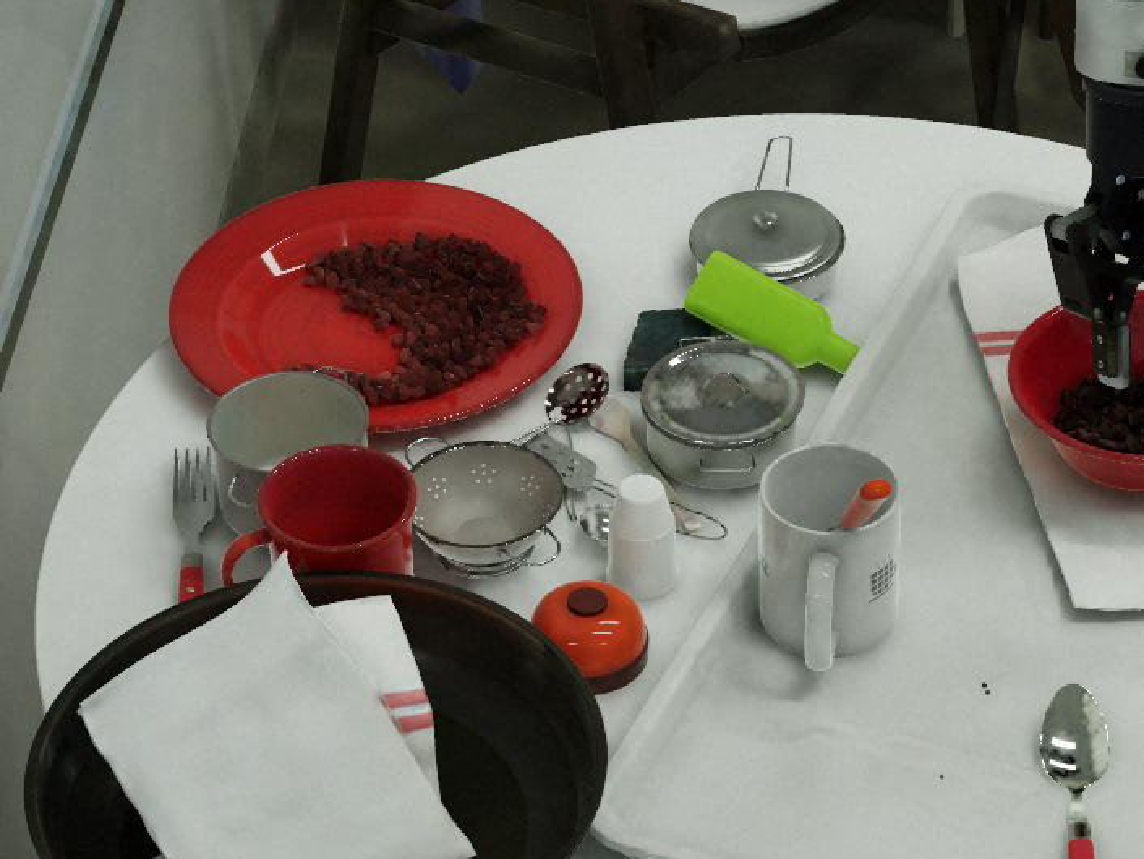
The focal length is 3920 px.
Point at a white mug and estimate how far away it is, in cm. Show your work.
Pixel: (804, 577)
Opposite edges: (830, 442), (830, 666)
Apparent size = 666 - 442 = 224 px
True size ≈ 13.4 cm
Distance from the camera = focal length * true size / apparent size = 3920 * 13.4 / 224 = 234.5 cm
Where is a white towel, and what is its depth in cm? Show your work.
Pixel: (237, 782)
Opposite edges: (129, 800), (425, 696)
Apparent size = sqrt((425 - 129)^2 + (800 - 696)^2) = 314 px
True size ≈ 17.0 cm
Distance from the camera = focal length * true size / apparent size = 3920 * 17.0 / 314 = 212.2 cm
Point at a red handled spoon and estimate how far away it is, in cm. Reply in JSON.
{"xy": [1083, 731], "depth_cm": 218.2}
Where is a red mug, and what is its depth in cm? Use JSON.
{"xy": [310, 512], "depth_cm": 228.6}
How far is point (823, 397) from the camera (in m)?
2.435
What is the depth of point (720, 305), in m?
2.451
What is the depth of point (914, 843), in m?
2.128
